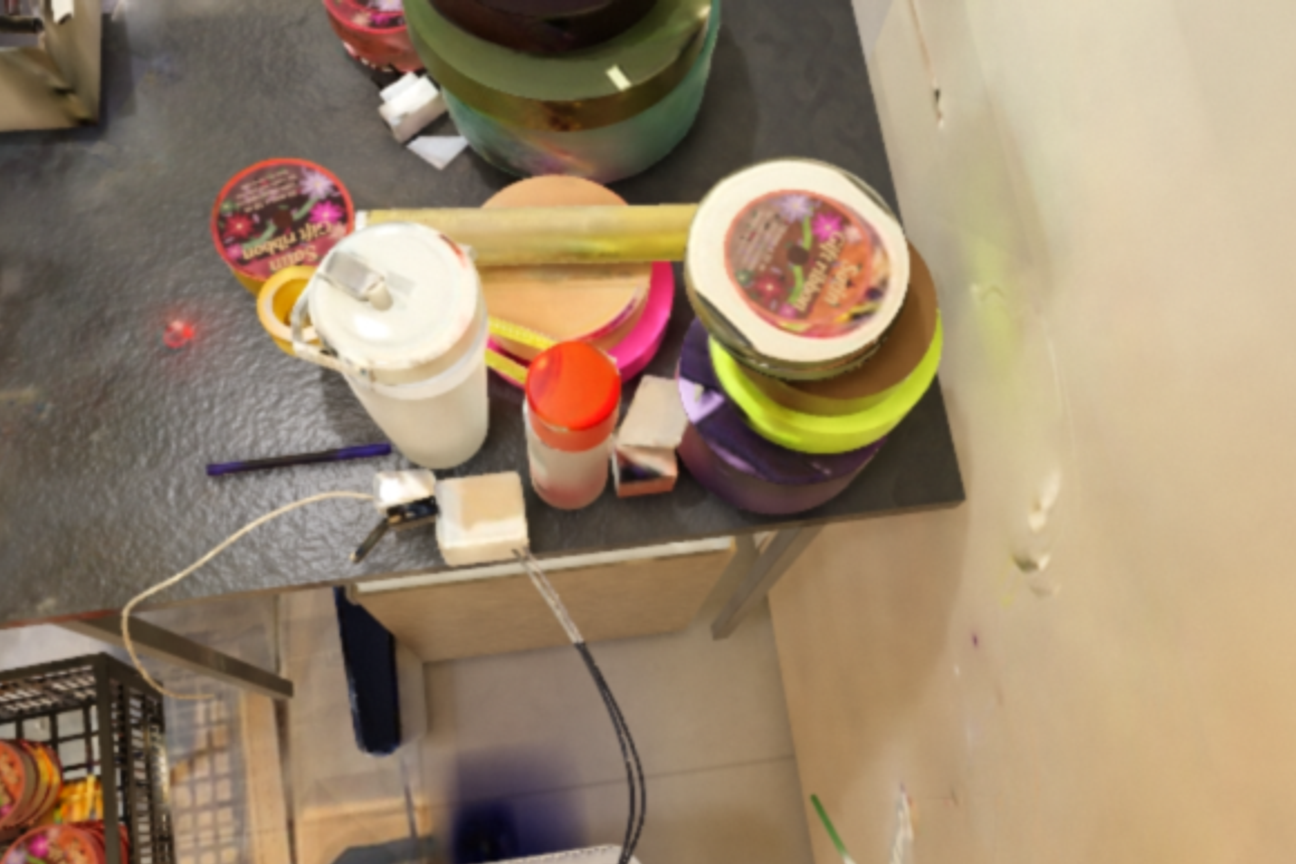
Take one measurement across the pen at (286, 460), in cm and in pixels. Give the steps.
Real span ≈ 13.0 cm
Opposite edges: (205, 470), (390, 448)
Span in pixels = √((390 − 205)² + (470 − 448)²) = 186 px
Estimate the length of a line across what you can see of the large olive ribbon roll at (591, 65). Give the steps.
Real span ≈ 18.9 cm
Opposite edges: (425, 65), (692, 65)
Span in pixels = 692 − 425 = 267 px
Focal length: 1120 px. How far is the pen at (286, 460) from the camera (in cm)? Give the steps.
Depth = focal length × real span / span in pixels = 1120 × 13.0 / 186 = 78.3 cm
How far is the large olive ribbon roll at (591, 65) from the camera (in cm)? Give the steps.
Depth = focal length × real span / span in pixels = 1120 × 18.9 / 267 = 79.3 cm
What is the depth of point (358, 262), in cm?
61.4
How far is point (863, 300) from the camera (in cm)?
65.0
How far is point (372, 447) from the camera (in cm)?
81.5
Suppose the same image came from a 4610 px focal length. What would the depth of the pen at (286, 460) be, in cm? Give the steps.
Depth = focal length × real span / span in pixels = 4610 × 13.0 / 186 = 322.2 cm
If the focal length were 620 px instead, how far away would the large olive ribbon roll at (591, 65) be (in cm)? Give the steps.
Depth = focal length × real span / span in pixels = 620 × 18.9 / 267 = 43.9 cm
